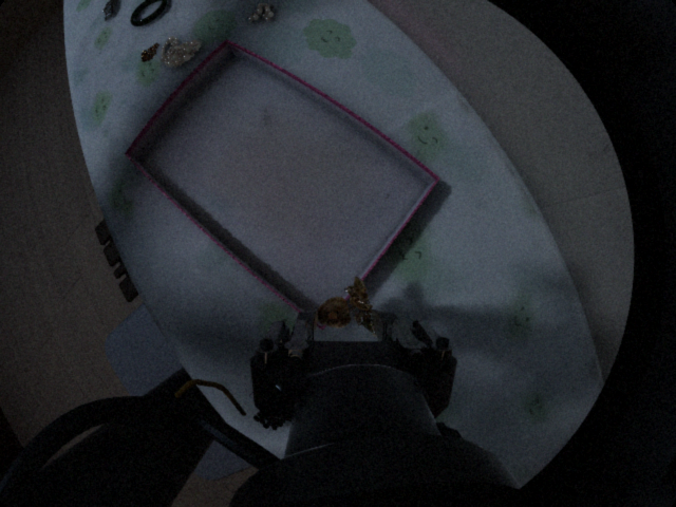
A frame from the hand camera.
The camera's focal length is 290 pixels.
Could you estimate how far the white pearl necklace at pixel [181, 55] is from the camera?
[A] 2.9 in
[B] 5.8 in
[C] 1.5 in
[D] 11.5 in
D
How far is it from the white pearl necklace at pixel [181, 55] over to the green jade bangle at pixel [137, 10]?
[A] 12.1 in
[B] 8.5 in
[C] 17.2 in
[D] 24.5 in
B
How far into the scene is the amber gem pendant at pixel [339, 310], counting from the camera?
[A] 8.8 in
[B] 78.1 in
[C] 18.2 in
[D] 37.7 in
A
How far away does the green jade bangle at pixel [137, 10] sit from the point where this was shot?
[A] 4.9 in
[B] 3.2 in
[C] 7.5 in
[D] 11.5 in
D
